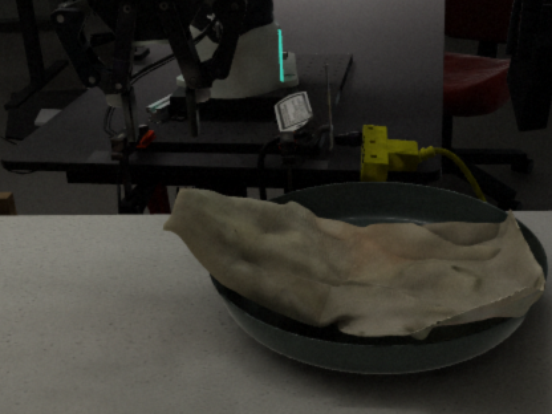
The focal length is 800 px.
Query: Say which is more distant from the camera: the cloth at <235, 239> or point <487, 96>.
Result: Point <487, 96>.
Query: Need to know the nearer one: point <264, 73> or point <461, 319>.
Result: Point <461, 319>.
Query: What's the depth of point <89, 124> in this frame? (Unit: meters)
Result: 1.231 m.
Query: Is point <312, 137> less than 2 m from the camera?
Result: Yep.
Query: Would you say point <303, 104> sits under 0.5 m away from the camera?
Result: Nope.
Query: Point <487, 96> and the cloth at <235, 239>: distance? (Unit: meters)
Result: 1.953 m.
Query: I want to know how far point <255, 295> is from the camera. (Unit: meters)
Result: 0.554 m.
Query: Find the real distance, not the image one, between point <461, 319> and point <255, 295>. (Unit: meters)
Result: 0.143 m.
